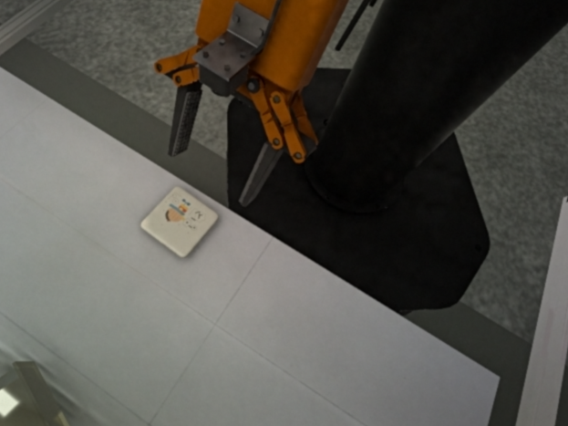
Operator: Which would the camera see as farther away: the spot at pixel (112, 349) or the spot at pixel (151, 182)?
Robot: The spot at pixel (151, 182).
Operator: Which would the camera see as farther away: the spot at pixel (145, 407) or the white square block at (166, 224)?
Robot: The white square block at (166, 224).
Operator: Along the viewing direction, how far away is the spot at pixel (395, 345)? A rough figure will do.
Robot: Around 31 centimeters.
Operator: Estimate depth: the spot at pixel (82, 227). A rough figure will do.
Robot: Around 30 centimeters.
Operator: How far off is the spot at pixel (182, 217) from whoever took this picture? A rough figure will do.
Robot: Around 31 centimeters.
Operator: From the camera, how far is the spot at pixel (391, 334)? A rough figure will do.
Robot: Around 31 centimeters.
Operator: Distance of the white square block at (166, 224) relative to the spot at pixel (112, 349)? A rough figure will do.
Robot: Around 12 centimeters.
Operator: Straight-line distance, the spot at pixel (182, 217) to the spot at pixel (395, 345)? A rough figure will do.
Robot: Around 24 centimeters.
